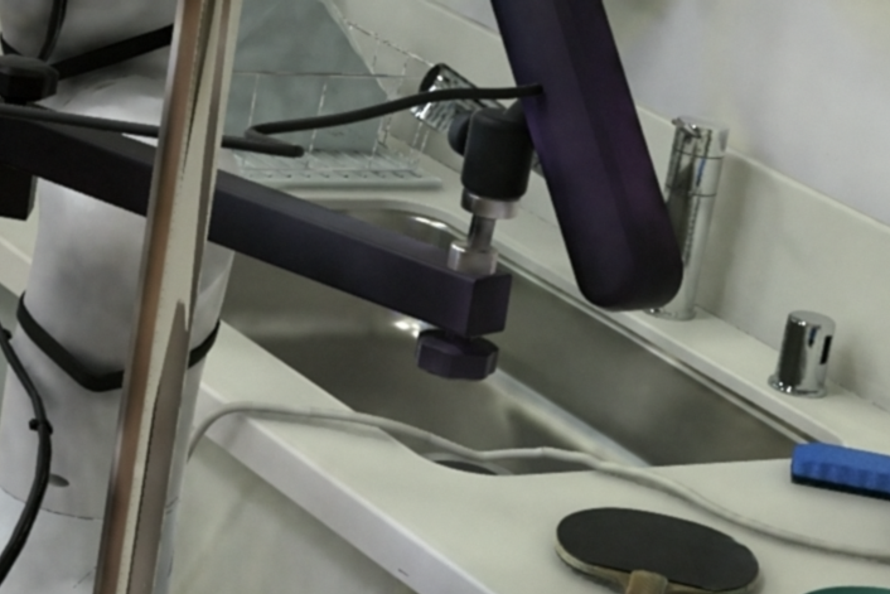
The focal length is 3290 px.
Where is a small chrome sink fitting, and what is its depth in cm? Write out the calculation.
Position in the image: (802, 334)
Edge pixels: (796, 397), (807, 310)
Size in pixels = √((807 - 796)² + (397 - 310)²) = 88 px
Actual size ≈ 7.8 cm
Depth = focal length · actual size / size in pixels = 3290 · 7.8 / 88 = 291.6 cm
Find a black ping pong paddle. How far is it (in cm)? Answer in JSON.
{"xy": [724, 570], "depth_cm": 241.2}
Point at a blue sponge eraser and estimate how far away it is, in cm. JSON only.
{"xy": [828, 464], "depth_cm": 266.0}
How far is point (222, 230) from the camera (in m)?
1.28
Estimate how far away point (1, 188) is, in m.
1.35
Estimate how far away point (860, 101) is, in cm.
293.1
